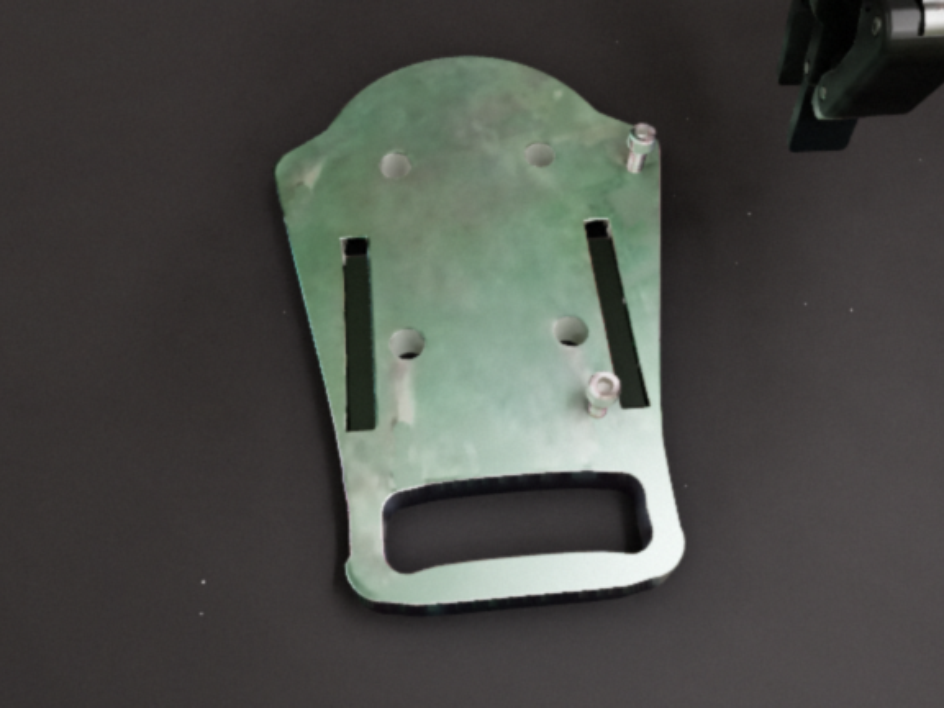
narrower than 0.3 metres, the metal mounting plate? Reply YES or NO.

YES

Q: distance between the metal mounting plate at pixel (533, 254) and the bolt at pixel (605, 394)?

0.088 metres

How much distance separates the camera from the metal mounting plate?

0.387 metres

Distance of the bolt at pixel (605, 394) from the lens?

0.327 metres

